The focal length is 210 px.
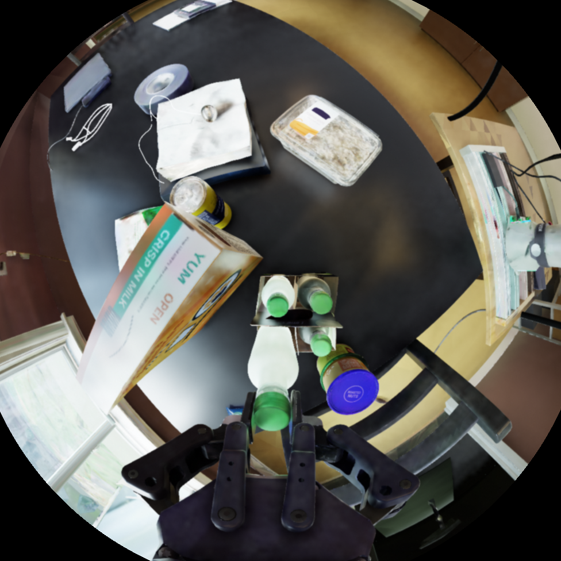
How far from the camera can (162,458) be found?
0.213 feet

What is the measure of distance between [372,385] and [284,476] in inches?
11.04

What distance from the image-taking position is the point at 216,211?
30.2 centimetres

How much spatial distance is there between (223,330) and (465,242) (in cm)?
62.2

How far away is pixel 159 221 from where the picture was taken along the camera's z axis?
0.108 metres

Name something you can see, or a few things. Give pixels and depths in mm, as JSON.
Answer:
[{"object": "nut can", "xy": [341, 375], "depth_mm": 297}, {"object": "white bottle", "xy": [268, 361], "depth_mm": 175}, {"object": "black chair", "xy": [481, 411], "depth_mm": 191}, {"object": "orange box", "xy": [195, 277], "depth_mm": 111}]

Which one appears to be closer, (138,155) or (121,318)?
(121,318)

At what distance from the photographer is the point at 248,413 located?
11.4 centimetres

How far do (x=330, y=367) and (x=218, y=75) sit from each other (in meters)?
0.720

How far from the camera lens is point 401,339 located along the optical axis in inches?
16.41

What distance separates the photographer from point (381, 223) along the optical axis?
0.391 meters

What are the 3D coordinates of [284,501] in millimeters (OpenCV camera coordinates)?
(2, 82, 49)

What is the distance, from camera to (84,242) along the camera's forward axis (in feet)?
1.275

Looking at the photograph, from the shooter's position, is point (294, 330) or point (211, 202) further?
point (294, 330)

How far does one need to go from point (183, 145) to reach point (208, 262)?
1.019 feet

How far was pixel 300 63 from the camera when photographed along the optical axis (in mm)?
346

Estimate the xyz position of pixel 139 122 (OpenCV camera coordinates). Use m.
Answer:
(-0.366, -0.410, 0.359)

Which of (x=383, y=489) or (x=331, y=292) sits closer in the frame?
(x=383, y=489)
